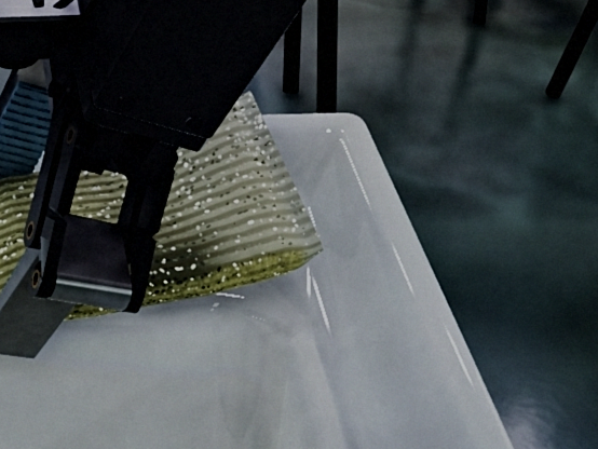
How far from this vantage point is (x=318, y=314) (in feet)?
1.276

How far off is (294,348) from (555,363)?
2.515 ft

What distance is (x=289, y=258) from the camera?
0.373m

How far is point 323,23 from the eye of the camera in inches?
47.78

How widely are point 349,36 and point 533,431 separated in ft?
2.999

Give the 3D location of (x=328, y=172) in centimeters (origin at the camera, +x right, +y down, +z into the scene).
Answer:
(1.3, -2.4, 44.7)

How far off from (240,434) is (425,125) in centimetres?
111.7

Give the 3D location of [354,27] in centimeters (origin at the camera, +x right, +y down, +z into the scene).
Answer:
(9.8, -34.9, 175.2)

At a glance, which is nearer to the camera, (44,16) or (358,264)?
(44,16)

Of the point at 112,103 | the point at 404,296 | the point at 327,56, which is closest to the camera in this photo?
the point at 112,103

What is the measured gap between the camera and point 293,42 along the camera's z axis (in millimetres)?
1491

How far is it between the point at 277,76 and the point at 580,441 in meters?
0.809

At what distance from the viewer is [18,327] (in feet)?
1.147

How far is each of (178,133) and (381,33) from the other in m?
1.483

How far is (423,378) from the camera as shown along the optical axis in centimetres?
34.1

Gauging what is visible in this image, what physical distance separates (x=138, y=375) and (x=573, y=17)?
164.1 centimetres

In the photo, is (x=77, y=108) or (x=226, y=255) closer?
(x=77, y=108)

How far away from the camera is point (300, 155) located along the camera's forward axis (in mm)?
456

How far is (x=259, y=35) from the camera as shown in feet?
0.917

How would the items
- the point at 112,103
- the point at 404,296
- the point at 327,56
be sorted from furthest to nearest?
the point at 327,56 → the point at 404,296 → the point at 112,103

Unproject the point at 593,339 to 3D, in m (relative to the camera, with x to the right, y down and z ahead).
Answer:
(0.335, 0.131, 1.121)

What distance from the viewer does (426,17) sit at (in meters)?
1.811

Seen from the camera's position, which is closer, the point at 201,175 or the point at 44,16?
the point at 44,16
